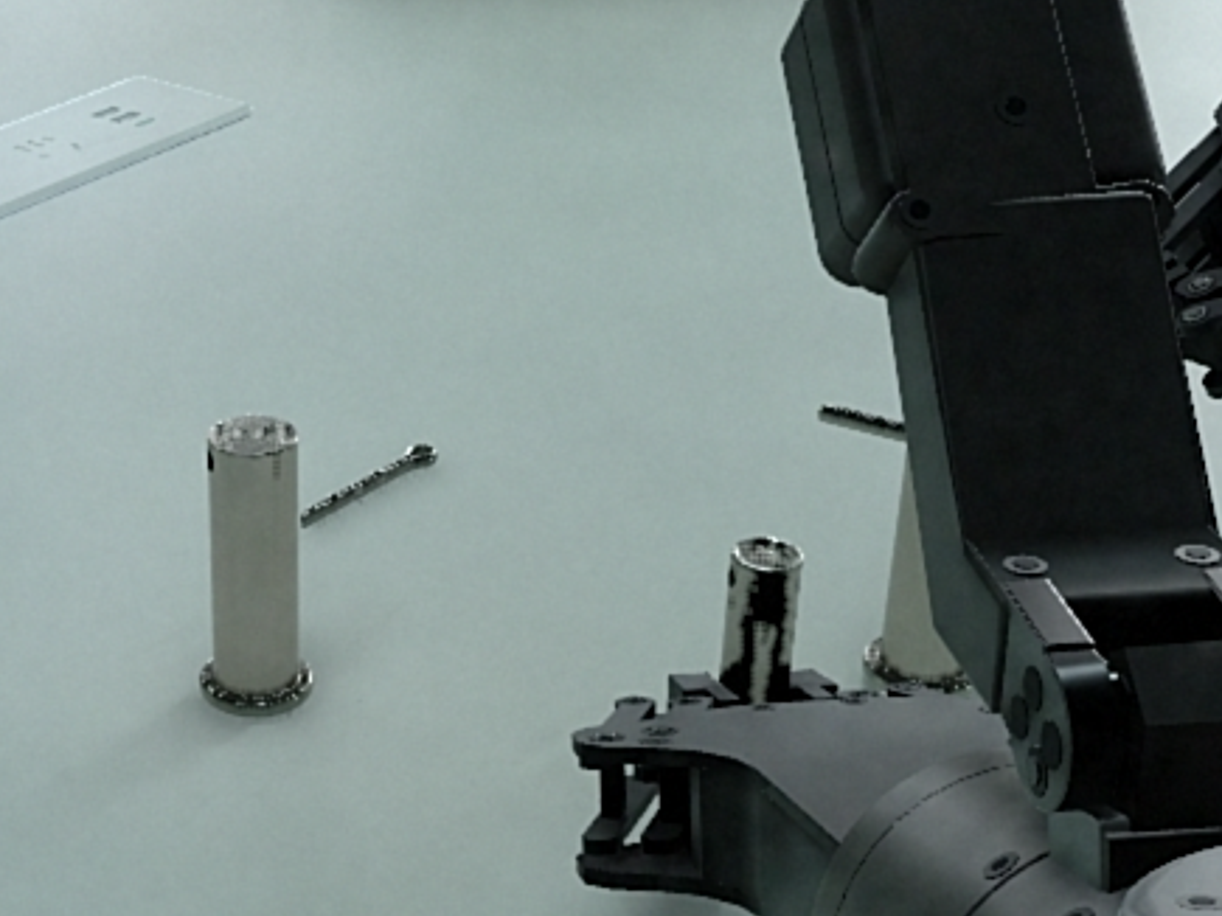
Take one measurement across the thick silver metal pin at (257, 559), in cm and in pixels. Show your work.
Real size ≈ 6.7 cm
Endpoints: (257, 416), (257, 715)
Apparent size = 715 - 416 = 299 px
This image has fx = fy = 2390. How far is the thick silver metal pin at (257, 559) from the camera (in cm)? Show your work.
Distance from the camera = focal length · real size / apparent size = 2390 · 6.7 / 299 = 53.6 cm
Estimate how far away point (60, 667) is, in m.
0.551
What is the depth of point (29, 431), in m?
0.659
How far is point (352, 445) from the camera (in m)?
0.649
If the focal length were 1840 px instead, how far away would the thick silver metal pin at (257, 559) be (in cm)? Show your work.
Distance from the camera = focal length · real size / apparent size = 1840 · 6.7 / 299 = 41.2 cm
